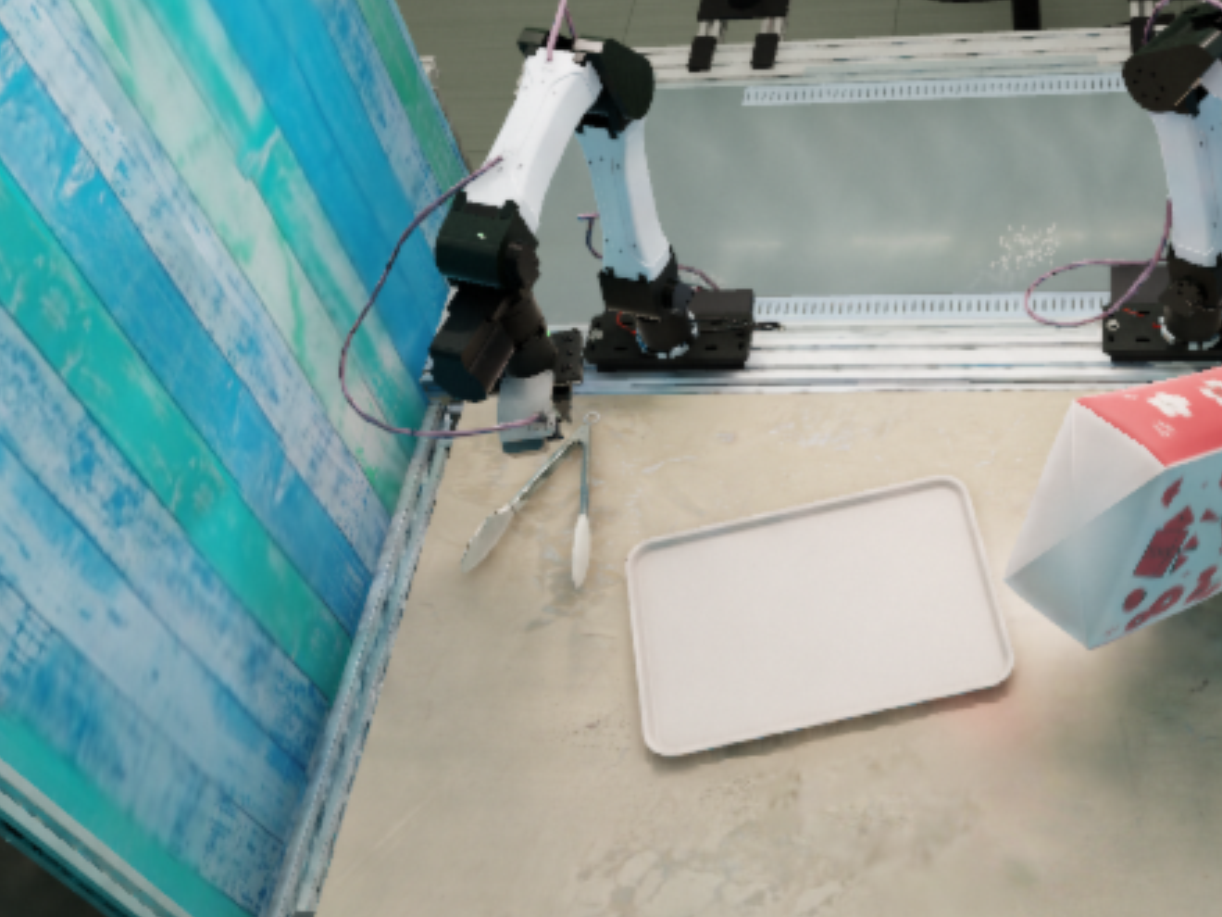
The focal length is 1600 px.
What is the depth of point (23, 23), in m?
1.236
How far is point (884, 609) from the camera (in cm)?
165.5
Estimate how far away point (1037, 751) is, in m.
1.540
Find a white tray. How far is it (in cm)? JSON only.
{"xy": [867, 598], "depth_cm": 166.6}
